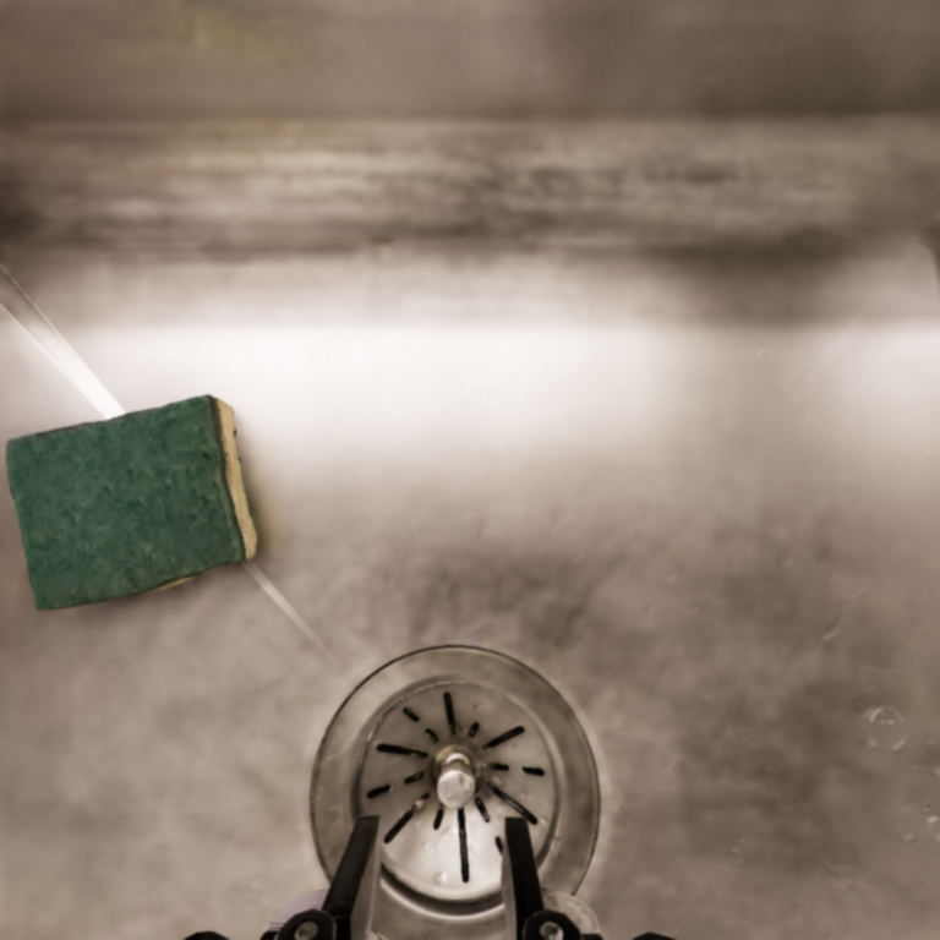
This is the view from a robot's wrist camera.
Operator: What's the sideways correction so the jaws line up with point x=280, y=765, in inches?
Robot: left 2.7 in
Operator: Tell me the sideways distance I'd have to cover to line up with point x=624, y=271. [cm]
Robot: right 8.0 cm
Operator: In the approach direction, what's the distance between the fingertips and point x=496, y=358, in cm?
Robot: 4.4 cm
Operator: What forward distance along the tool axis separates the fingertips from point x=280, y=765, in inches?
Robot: 1.8 in
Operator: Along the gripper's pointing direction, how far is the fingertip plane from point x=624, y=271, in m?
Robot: 0.042 m
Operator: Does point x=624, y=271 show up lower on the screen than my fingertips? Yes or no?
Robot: no
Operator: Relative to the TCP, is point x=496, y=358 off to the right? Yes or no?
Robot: yes
